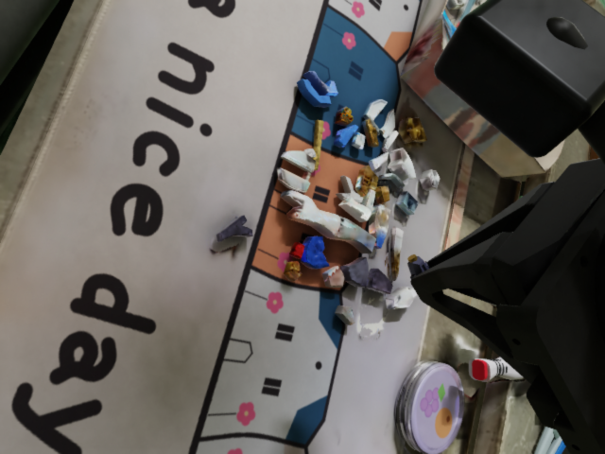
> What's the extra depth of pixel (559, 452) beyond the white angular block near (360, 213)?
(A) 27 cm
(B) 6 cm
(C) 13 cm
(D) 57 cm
B
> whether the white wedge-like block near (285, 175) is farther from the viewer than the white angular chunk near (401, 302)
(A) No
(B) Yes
A
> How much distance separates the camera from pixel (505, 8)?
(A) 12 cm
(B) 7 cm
A
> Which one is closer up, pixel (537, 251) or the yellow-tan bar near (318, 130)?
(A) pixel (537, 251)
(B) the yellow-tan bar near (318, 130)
A
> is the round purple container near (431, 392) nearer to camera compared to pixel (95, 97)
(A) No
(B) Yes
A
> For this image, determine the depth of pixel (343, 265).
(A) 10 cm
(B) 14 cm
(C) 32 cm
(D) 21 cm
C
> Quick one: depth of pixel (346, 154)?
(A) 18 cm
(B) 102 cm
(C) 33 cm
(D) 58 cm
C
